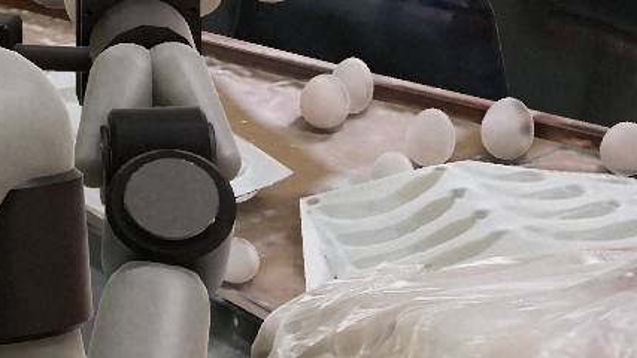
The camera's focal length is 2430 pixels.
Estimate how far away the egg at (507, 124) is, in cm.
195.2
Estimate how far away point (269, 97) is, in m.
2.045
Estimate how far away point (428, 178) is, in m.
1.835
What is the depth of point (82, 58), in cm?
130.0
